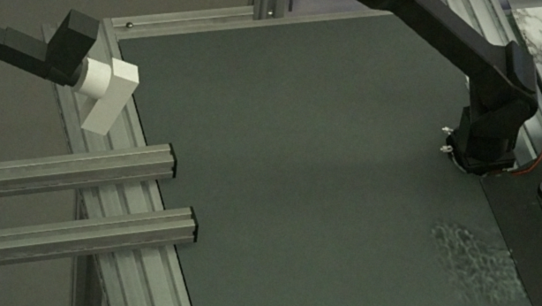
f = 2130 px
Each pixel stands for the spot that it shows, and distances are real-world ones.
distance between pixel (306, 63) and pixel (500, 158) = 0.29 meters
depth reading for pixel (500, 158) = 2.60 meters
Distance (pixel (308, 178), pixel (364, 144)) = 0.09 meters
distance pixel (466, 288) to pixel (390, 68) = 0.37 meters
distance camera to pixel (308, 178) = 2.58 meters
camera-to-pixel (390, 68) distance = 2.73 meters
